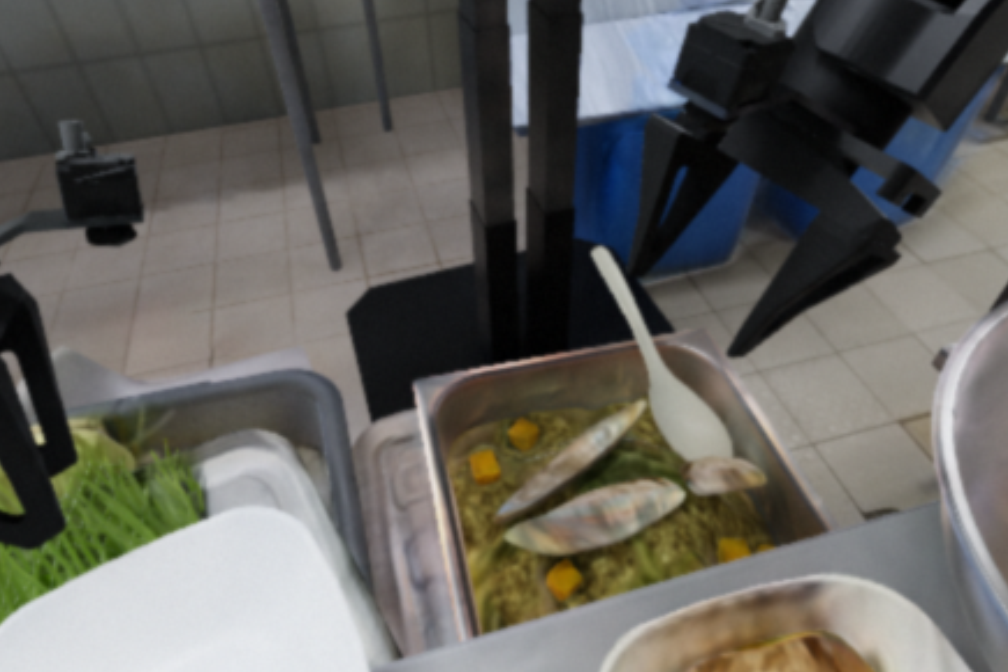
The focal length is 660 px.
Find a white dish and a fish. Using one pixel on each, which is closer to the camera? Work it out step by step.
White dish: at (870, 633), depth ≈ 28.0 cm
Fish: at (575, 462), depth ≈ 46.0 cm
Compare the depths: 28.0 < 46.0
Closer: white dish
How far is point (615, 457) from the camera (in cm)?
48.0
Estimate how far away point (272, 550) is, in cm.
31.8
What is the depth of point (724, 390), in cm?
53.6
